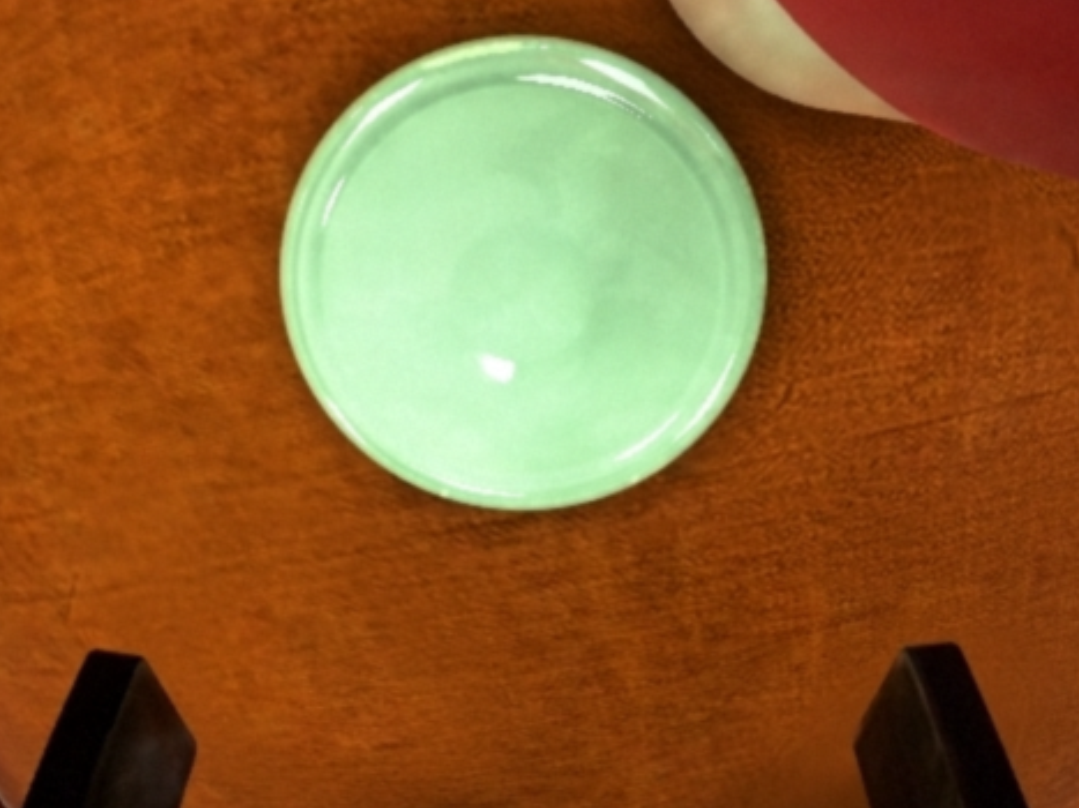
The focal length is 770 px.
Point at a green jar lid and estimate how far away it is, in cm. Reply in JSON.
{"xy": [539, 298], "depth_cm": 12.7}
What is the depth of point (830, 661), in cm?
17.2
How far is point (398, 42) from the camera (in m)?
0.119
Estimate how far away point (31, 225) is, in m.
0.130
